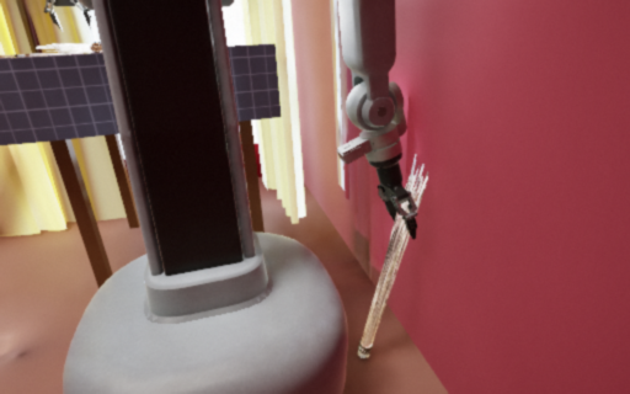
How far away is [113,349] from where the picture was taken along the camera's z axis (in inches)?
25.85

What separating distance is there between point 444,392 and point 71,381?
0.752m

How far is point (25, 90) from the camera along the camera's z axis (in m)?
0.882

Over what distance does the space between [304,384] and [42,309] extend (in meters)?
1.019

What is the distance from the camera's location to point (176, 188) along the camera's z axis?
684mm

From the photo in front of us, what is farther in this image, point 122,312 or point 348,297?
point 348,297

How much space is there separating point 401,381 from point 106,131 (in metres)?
0.972

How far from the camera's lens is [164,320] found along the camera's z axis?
0.705 metres

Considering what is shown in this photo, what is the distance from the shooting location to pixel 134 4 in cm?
60.7

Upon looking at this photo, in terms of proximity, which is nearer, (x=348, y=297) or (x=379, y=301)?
(x=379, y=301)

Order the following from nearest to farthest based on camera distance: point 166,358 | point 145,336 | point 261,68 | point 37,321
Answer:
point 166,358 → point 145,336 → point 261,68 → point 37,321

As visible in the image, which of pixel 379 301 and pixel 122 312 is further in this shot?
pixel 379 301

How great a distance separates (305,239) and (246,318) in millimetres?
820

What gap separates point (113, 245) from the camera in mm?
1553

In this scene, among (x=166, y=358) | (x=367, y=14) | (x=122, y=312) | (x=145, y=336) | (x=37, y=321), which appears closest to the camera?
(x=367, y=14)

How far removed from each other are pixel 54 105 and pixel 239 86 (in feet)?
1.489

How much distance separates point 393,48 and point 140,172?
50.0cm

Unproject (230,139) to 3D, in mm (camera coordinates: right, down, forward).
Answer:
(-160, -109, 699)

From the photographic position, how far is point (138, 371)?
0.611 metres

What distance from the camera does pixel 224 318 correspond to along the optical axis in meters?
0.711

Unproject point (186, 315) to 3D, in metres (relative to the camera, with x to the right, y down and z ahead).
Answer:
(-0.248, 0.229, 0.710)

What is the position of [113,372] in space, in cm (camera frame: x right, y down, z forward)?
(-33.5, 29.2, 61.4)

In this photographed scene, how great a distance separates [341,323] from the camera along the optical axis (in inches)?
29.22
